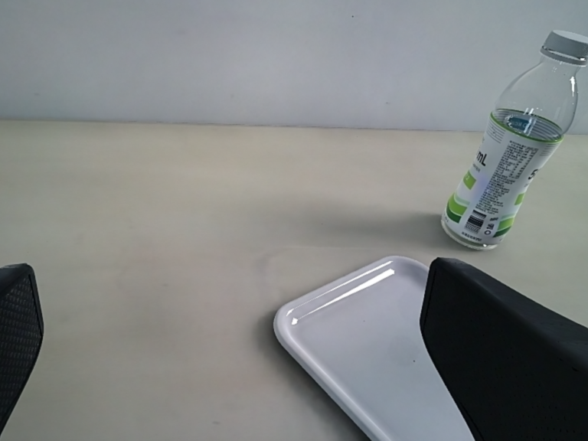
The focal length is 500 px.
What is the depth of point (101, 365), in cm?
36.4
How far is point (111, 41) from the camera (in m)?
0.614
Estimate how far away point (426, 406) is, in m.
0.375
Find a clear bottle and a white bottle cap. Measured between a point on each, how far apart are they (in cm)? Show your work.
Clear bottle: at (499, 196), depth ≈ 52.2 cm
White bottle cap: at (580, 47), depth ≈ 44.0 cm
Offset across the image ≈ 12.9 cm
Depth offset = 52.2 - 44.0 = 8.2 cm
Total distance = √(offset across the image² + depth offset²) = √(12.9² + 8.2²) = 15.3 cm
